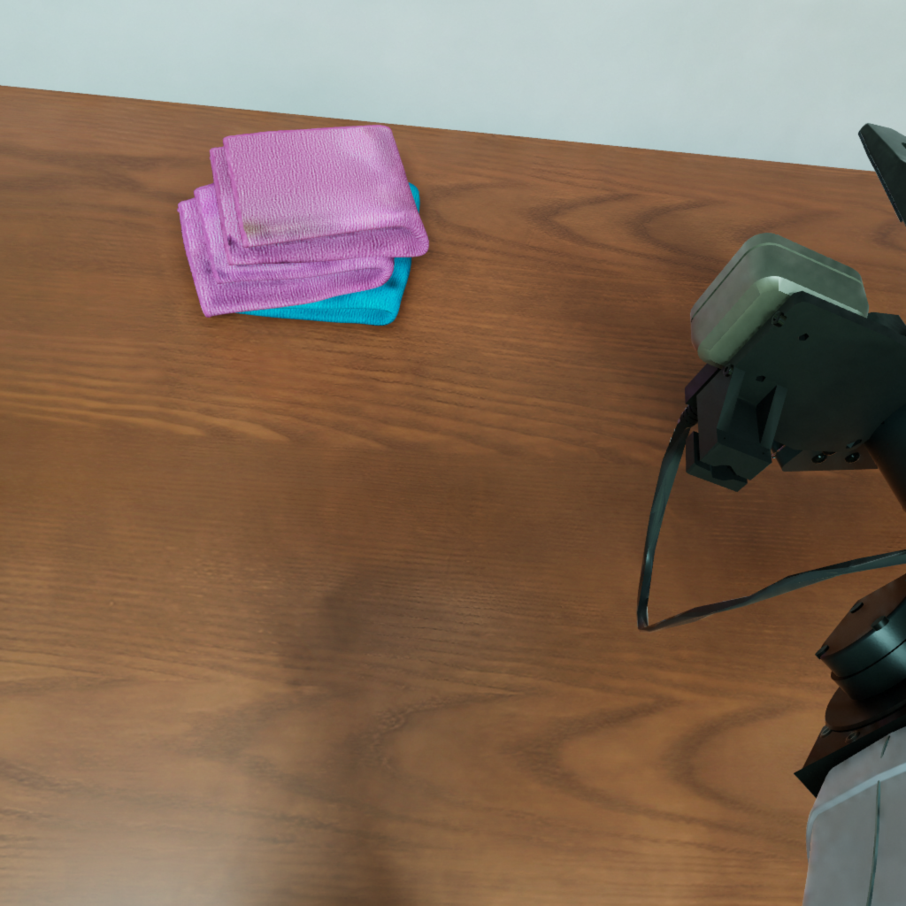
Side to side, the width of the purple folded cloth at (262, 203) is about 15 cm.
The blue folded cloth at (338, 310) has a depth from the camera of 64 cm.
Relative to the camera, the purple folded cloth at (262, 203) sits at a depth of 59 cm.
